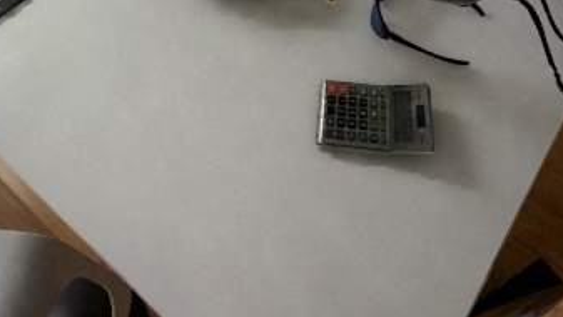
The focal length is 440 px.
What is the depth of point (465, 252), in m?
0.499
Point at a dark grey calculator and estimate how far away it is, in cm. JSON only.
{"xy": [380, 119], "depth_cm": 57.7}
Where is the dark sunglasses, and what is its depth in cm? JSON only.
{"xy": [381, 29], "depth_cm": 64.5}
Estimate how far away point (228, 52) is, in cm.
66.0
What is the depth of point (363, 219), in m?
0.521
